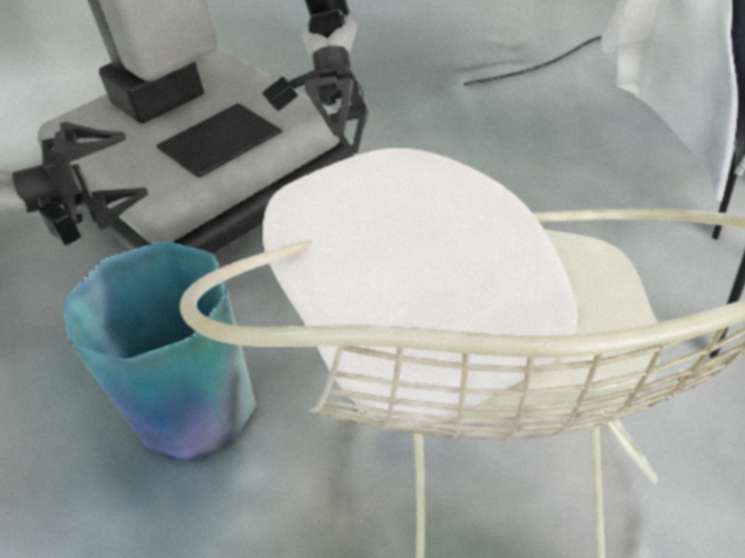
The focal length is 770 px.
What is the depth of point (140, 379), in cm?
106.5
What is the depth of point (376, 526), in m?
1.153
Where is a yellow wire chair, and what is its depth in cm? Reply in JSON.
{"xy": [608, 344], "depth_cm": 43.2}
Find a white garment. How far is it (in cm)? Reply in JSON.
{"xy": [700, 108], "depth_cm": 103.4}
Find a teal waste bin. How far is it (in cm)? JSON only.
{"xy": [141, 365], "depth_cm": 104.6}
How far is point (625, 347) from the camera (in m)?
0.434
